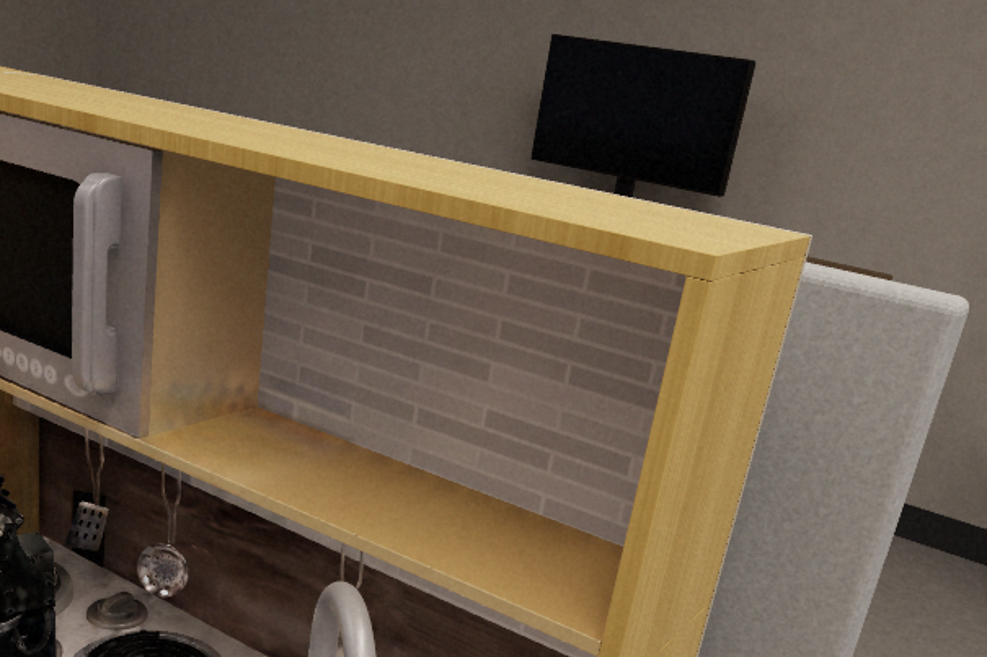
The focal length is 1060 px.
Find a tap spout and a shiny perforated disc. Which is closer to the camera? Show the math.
Tap spout: pixel (345, 602), depth ≈ 63.3 cm
Shiny perforated disc: pixel (175, 555), depth ≈ 91.5 cm
Comparison: 63.3 < 91.5
Closer: tap spout
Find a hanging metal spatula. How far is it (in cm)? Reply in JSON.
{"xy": [77, 517], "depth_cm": 96.0}
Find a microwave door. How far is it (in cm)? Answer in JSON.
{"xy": [53, 291], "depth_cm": 76.3}
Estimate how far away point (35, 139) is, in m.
0.724
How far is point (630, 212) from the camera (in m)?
0.585
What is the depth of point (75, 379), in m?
0.718
